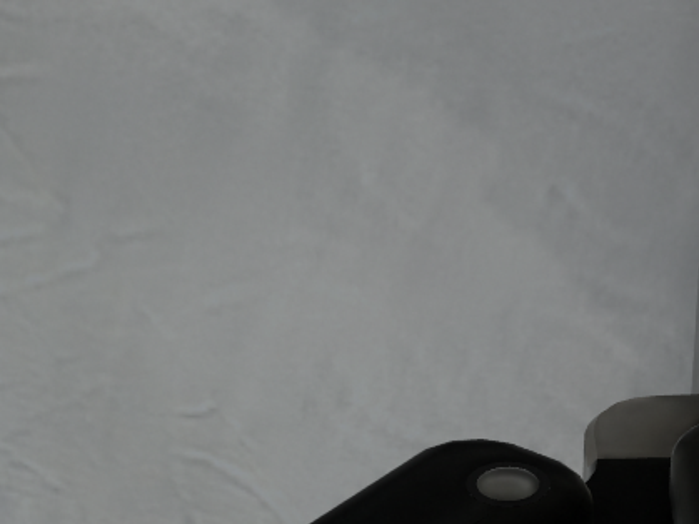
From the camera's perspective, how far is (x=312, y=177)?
0.208 meters

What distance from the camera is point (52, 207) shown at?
211 mm

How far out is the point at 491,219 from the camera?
208 millimetres

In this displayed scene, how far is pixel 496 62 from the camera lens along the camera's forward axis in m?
0.201

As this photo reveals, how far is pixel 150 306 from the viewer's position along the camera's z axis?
0.215 meters

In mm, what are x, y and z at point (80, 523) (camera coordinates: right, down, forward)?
(-35, 34, 228)

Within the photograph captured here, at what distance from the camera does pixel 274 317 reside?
215mm

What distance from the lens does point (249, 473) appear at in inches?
8.81

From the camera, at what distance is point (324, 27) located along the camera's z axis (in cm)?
20.0

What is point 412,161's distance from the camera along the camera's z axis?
0.676 feet

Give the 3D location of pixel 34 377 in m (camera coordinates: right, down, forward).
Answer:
(-0.040, 0.015, 0.220)

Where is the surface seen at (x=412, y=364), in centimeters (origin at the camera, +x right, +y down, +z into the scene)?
(0.8, 1.3, 21.6)
